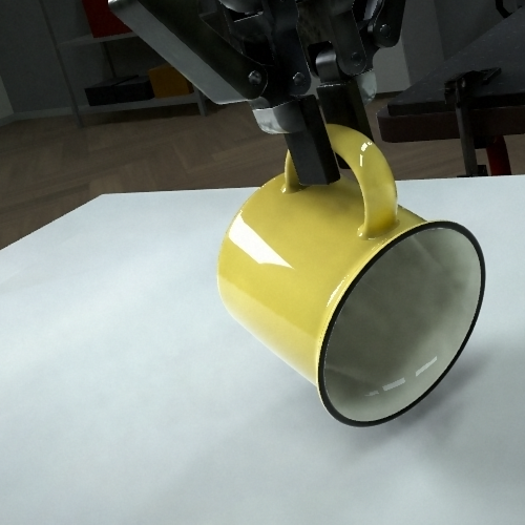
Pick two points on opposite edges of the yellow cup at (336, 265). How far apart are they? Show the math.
True size ≈ 12.0 cm
Opposite edges: (256, 191), (450, 369)
Apparent size = √((450 - 256)² + (369 - 191)²) = 263 px
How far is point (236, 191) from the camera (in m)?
0.814
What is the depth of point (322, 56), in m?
0.355
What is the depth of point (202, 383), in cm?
48.1
